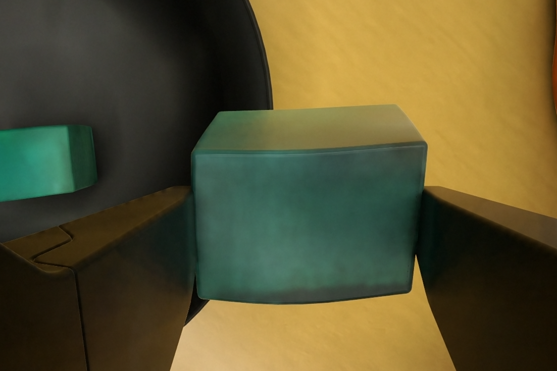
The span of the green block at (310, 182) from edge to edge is 4 centimeters.
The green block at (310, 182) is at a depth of 10 centimeters.
